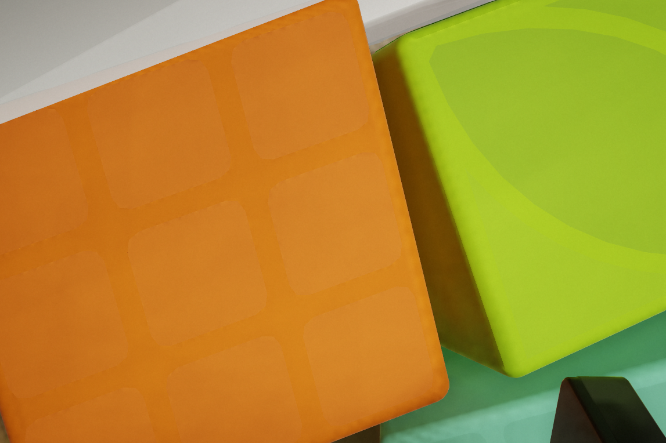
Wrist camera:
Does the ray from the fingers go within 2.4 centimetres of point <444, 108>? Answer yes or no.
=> no
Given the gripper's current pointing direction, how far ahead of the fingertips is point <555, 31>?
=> 2.2 centimetres
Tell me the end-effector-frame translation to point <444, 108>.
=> 3.1 centimetres to the right, 3.3 centimetres up and 1.6 centimetres forward
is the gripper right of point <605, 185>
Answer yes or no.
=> no
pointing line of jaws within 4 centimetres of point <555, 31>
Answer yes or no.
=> no
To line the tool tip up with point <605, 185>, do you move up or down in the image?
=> up
